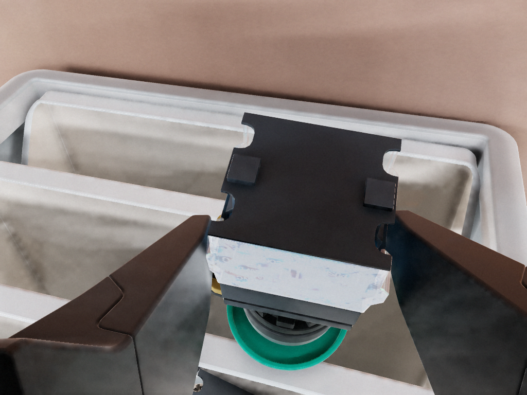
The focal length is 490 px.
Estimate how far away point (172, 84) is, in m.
0.30
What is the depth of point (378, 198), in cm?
9.0
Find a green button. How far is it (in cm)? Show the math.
Position in the image: (293, 257)
Opposite edges: (208, 231), (391, 263)
Size in pixels = √((391 − 208)² + (263 − 231)²) = 186 px
True size ≈ 3.2 cm
Depth = focal length × true size / size in pixels = 490 × 3.2 / 186 = 8.4 cm
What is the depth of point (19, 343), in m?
0.04
